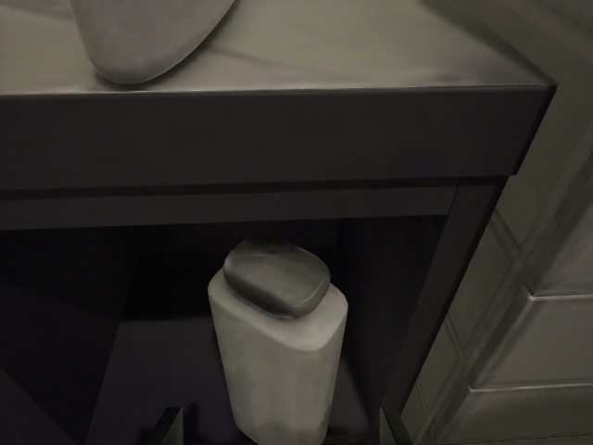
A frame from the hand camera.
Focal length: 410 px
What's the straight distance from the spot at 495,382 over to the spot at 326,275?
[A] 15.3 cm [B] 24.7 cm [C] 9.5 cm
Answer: C
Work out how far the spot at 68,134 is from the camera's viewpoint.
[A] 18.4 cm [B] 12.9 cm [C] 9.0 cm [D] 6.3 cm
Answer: B
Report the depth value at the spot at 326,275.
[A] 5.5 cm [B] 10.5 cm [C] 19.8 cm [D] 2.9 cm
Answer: C
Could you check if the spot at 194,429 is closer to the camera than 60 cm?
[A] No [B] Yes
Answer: B
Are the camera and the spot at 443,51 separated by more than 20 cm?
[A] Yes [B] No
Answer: B
